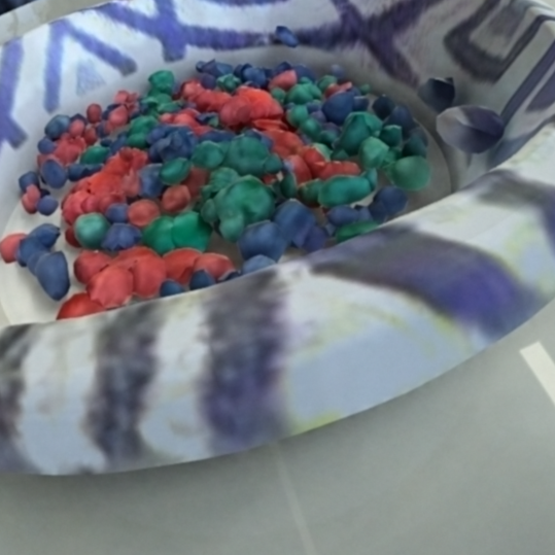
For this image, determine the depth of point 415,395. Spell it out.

Seven centimetres

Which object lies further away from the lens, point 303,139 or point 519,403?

Point 303,139

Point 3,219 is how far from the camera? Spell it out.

Eleven centimetres

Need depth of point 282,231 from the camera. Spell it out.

Eight centimetres

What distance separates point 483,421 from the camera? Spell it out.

Six centimetres

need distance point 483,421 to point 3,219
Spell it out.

Eleven centimetres

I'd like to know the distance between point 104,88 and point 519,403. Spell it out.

Thirteen centimetres

